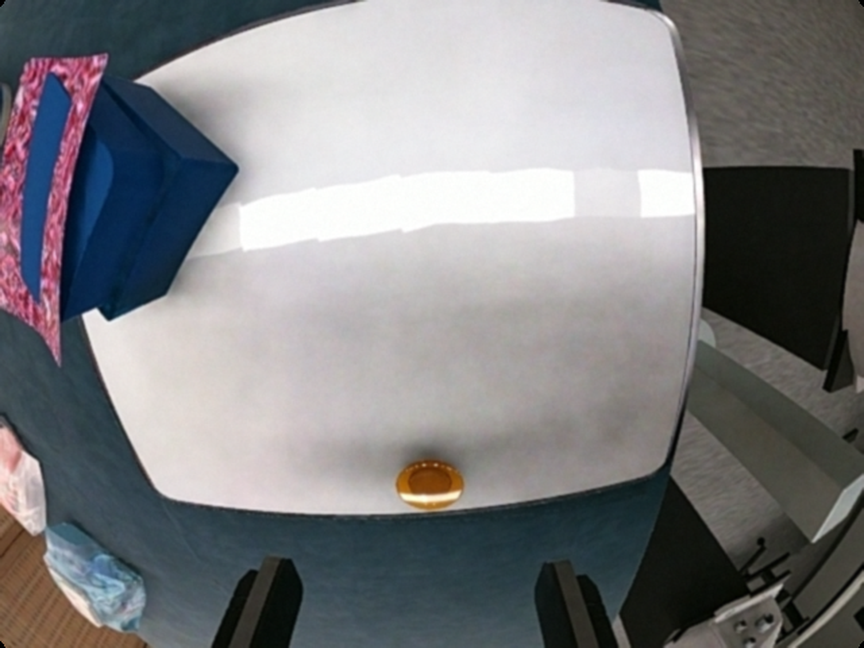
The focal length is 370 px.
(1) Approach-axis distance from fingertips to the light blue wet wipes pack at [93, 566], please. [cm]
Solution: 4.5 centimeters.
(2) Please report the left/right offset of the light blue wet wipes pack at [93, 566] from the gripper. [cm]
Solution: Left by 32.3 centimeters.
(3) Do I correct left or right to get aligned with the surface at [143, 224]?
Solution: Left.
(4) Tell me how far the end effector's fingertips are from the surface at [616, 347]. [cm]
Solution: 11.3 centimeters.
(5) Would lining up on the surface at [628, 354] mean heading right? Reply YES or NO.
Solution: YES.
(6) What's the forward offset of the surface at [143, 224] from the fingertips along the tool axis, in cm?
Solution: 2.6 centimeters.
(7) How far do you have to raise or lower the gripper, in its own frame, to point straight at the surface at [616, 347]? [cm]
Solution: Up by 4.9 centimeters.
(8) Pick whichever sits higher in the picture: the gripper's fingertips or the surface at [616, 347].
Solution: The surface at [616, 347].
